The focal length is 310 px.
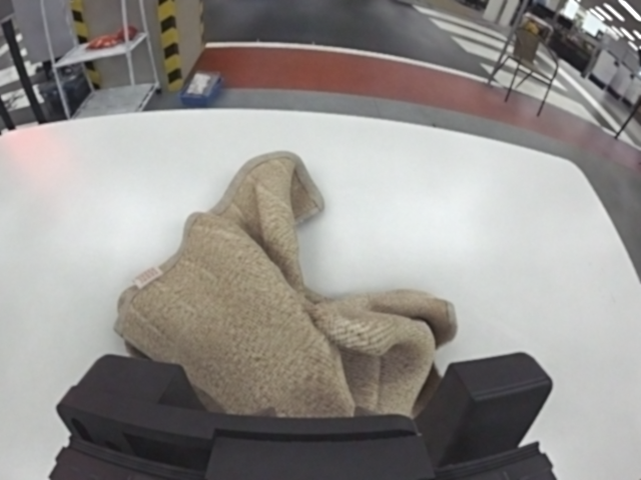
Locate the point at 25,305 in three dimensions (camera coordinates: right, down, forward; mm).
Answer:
(-304, 68, 215)

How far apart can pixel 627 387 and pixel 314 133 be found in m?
0.571

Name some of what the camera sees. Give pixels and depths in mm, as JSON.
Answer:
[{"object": "rack", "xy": [134, 94], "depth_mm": 1405}, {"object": "blue bin", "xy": [196, 101], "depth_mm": 1687}]

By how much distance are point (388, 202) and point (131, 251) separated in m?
0.282

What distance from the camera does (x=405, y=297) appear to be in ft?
0.788

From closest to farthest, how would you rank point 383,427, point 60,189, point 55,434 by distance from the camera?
point 383,427
point 55,434
point 60,189

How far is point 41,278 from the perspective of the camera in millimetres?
235

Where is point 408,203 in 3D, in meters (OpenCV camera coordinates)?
(0.103, -0.043, 0.355)

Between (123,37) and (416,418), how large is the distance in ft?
6.561

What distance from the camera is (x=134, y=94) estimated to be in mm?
1405

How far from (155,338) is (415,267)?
0.244 meters

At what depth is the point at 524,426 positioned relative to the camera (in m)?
0.046

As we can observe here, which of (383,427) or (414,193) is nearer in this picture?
(383,427)

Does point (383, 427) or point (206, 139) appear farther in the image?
point (206, 139)

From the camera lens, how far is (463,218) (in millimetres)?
355

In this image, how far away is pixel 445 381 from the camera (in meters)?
0.052

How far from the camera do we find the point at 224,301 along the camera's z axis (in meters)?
0.192

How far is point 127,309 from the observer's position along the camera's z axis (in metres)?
0.201
